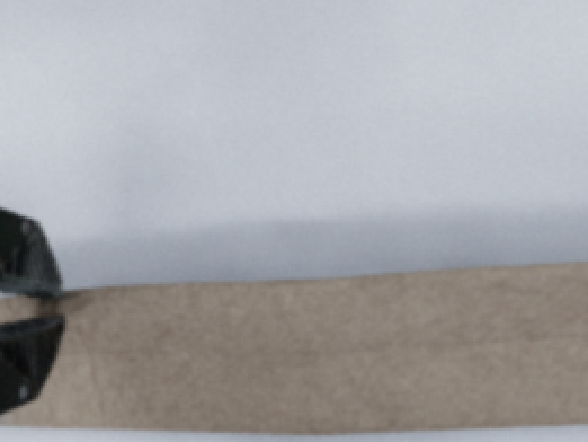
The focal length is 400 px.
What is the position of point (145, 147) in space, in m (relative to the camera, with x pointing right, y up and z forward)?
(-0.090, 0.042, 0.227)

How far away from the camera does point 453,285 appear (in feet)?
0.685

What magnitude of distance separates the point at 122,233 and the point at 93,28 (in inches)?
4.80

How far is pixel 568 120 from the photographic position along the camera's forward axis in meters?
0.259

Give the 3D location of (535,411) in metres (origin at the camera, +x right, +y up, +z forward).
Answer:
(0.115, -0.100, 0.236)

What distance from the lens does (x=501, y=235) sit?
0.823 ft

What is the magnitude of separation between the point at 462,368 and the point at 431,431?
4.3 centimetres

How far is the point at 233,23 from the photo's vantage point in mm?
239

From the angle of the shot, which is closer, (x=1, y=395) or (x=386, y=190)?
(x=1, y=395)

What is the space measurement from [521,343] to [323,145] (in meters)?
0.141

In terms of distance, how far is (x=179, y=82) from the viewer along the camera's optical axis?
232 mm

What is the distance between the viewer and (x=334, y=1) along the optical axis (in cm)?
24.7

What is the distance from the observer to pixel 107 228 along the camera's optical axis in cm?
22.0

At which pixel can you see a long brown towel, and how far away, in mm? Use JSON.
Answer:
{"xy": [433, 334], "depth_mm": 221}

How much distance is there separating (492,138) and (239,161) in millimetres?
131

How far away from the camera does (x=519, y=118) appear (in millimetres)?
256
